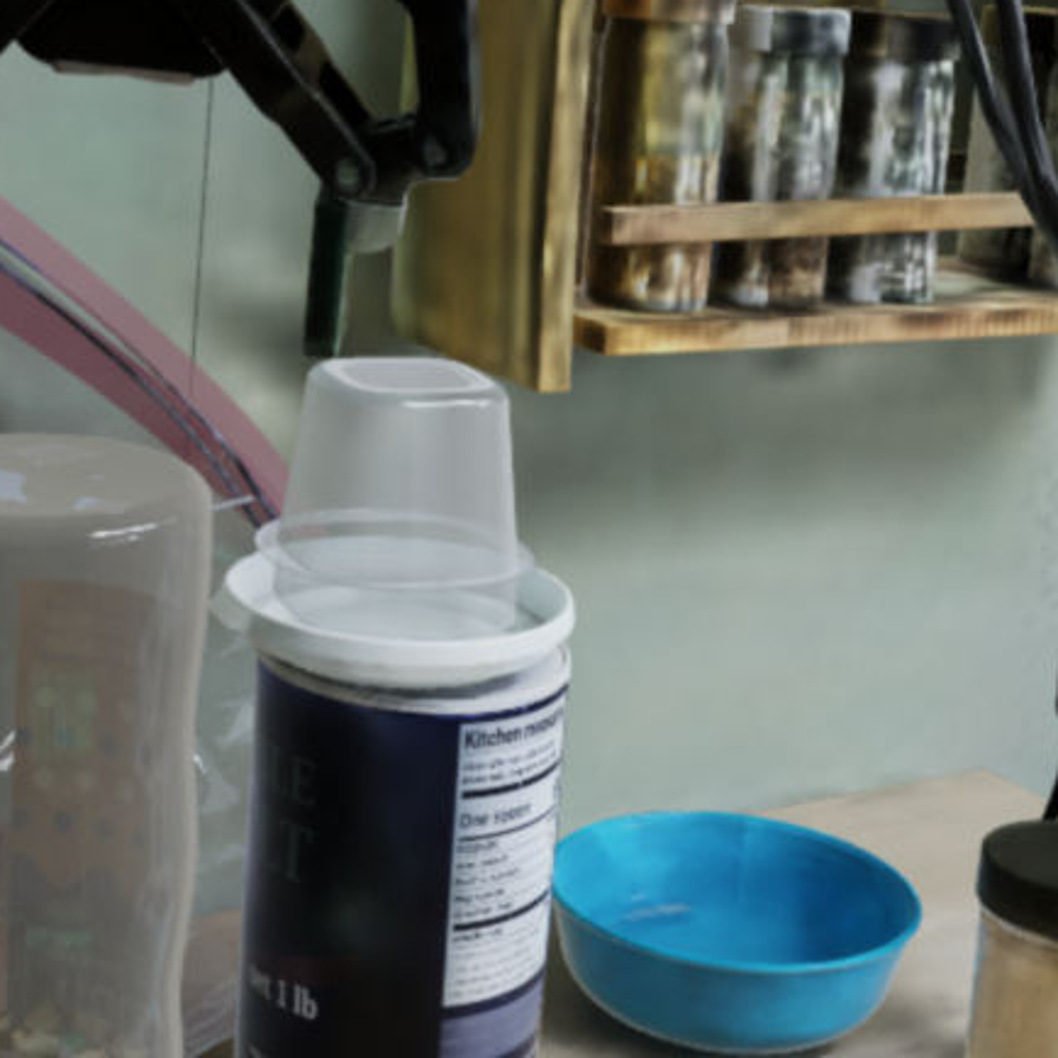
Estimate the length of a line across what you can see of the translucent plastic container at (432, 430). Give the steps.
Physical span ≈ 6.1 cm
Edge pixels: (285, 498), (513, 498)
Apparent span = 513 - 285 = 228 px
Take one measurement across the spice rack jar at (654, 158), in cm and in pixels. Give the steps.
Physical span ≈ 9.1 cm
Edge pixels: (641, 314), (667, 22)
Apparent span = √((667 - 641)² + (314 - 22)²) = 293 px
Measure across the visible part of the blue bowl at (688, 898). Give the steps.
Physical span ≈ 11.0 cm
Edge pixels: (558, 933), (913, 933)
Apparent span = 913 - 558 = 355 px
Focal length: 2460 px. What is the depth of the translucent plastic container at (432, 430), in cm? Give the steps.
Depth = focal length × physical span / apparent span = 2460 × 6.1 / 228 = 65.8 cm
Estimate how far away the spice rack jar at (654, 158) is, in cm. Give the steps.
Depth = focal length × physical span / apparent span = 2460 × 9.1 / 293 = 76.4 cm
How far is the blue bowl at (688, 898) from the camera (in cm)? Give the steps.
Depth = focal length × physical span / apparent span = 2460 × 11.0 / 355 = 76.2 cm
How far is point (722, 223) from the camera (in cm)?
76.3
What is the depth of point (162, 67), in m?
0.52
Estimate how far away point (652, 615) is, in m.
0.91
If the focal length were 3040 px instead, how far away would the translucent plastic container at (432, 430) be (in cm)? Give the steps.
Depth = focal length × physical span / apparent span = 3040 × 6.1 / 228 = 81.3 cm
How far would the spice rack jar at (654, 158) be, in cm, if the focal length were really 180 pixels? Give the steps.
Depth = focal length × physical span / apparent span = 180 × 9.1 / 293 = 5.6 cm
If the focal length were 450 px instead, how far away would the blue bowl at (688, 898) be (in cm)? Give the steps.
Depth = focal length × physical span / apparent span = 450 × 11.0 / 355 = 13.9 cm
